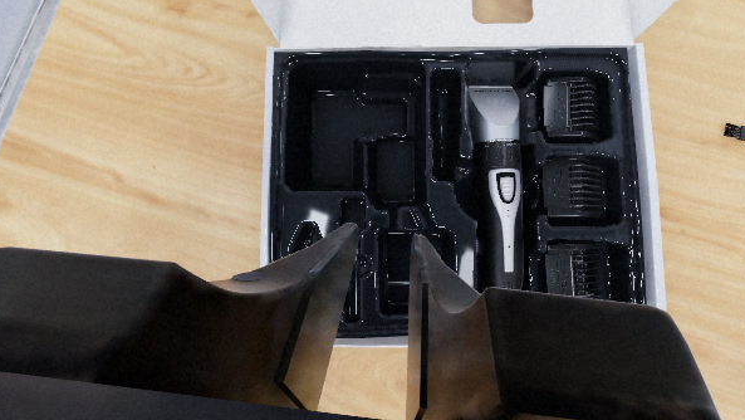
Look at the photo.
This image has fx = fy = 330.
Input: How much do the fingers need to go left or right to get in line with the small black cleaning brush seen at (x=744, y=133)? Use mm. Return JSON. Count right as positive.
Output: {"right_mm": 296}
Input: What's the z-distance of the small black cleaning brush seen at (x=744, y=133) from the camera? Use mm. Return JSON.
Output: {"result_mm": 290}
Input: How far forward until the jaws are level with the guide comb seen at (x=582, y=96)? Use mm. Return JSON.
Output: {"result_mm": 152}
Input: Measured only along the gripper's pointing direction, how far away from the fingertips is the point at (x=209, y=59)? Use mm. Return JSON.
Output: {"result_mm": 195}
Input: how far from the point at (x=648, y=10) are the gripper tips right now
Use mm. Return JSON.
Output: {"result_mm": 243}
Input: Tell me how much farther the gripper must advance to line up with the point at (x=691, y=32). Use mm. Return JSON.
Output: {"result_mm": 256}
